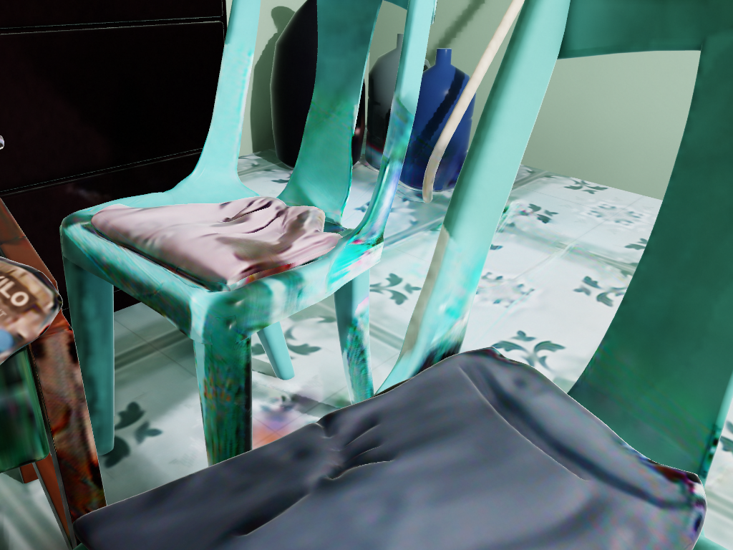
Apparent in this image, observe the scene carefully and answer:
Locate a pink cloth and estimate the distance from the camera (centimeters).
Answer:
(178, 231), 82.2 centimeters

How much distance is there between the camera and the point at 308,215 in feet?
3.022

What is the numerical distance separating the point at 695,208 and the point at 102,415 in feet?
2.993

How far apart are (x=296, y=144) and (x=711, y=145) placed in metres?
2.036

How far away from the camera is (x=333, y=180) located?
1.044 metres

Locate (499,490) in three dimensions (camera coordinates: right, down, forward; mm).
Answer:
(74, 121, 367)

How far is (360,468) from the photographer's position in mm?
366

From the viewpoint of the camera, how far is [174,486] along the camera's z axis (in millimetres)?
355

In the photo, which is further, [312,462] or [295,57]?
[295,57]

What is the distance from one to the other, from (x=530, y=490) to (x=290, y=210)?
0.652 metres

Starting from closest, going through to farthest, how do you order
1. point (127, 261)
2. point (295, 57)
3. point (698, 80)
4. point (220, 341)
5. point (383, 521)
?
point (383, 521)
point (698, 80)
point (220, 341)
point (127, 261)
point (295, 57)

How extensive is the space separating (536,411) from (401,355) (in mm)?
168

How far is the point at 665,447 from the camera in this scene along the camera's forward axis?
0.498 meters

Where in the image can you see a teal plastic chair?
(351, 257)

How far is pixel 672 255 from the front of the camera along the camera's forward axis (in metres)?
0.493

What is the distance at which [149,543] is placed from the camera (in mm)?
316

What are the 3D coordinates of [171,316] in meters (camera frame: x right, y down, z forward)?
(-0.231, 0.049, 0.776)

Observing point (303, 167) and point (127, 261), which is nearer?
point (127, 261)

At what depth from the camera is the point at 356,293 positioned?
96.1 cm
